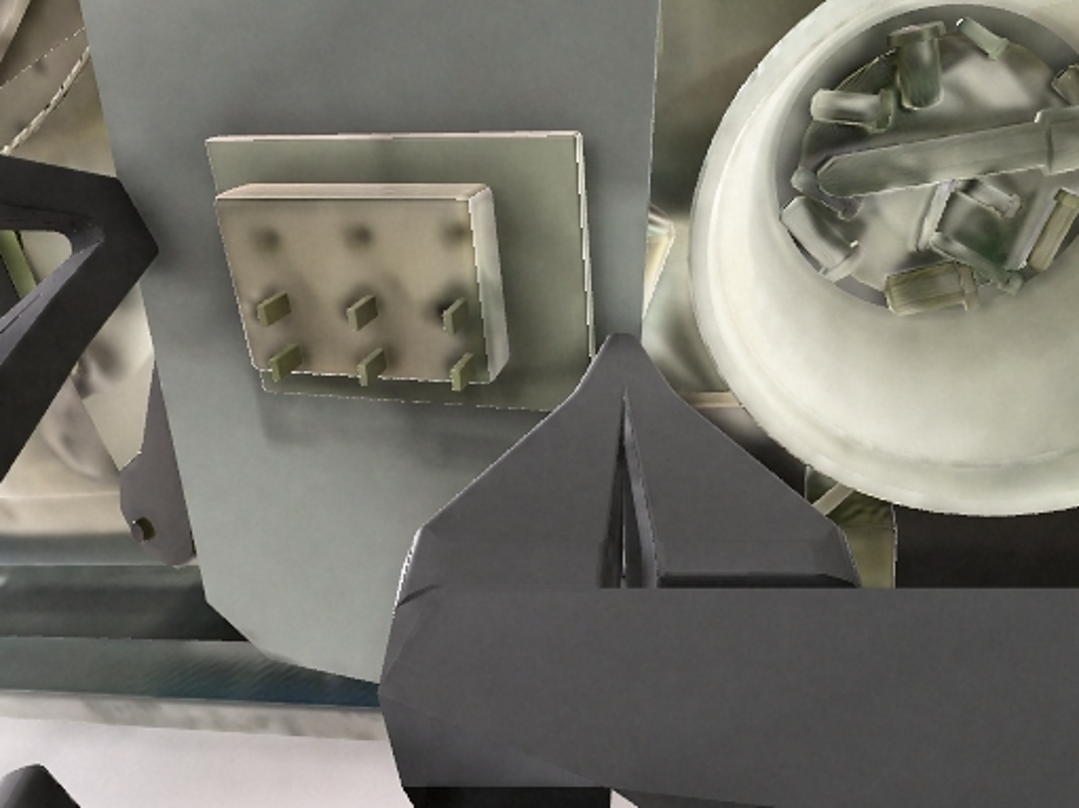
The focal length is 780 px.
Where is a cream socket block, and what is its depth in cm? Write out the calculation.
Position in the image: (338, 287)
Endpoints: (230, 275), (591, 270)
Size in the image = sqrt((591 - 230)^2 + (275 - 270)^2) = 361 px
Actual size: about 6.5 cm
Depth = focal length * actual size / size in the image = 780 * 6.5 / 361 = 14.0 cm
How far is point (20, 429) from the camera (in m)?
0.116
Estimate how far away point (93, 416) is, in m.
0.333
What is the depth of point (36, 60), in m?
0.273
